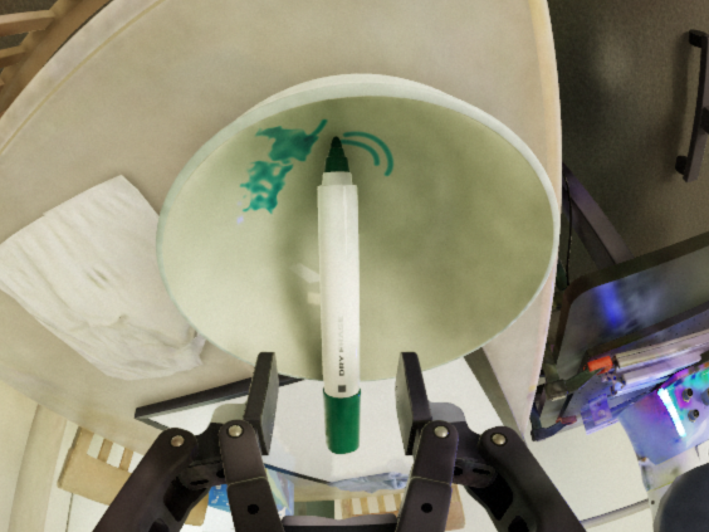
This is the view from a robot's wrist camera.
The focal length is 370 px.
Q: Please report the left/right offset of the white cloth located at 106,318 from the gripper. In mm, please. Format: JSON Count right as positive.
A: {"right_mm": -184}
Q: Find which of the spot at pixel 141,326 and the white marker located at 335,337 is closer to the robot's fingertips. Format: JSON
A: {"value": "white marker located at 335,337"}
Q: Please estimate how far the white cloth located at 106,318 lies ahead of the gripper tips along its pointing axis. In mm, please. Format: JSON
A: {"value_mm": 93}
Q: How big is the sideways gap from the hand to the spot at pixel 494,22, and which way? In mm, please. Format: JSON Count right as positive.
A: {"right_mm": 67}
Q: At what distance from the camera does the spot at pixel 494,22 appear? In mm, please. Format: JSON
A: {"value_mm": 119}
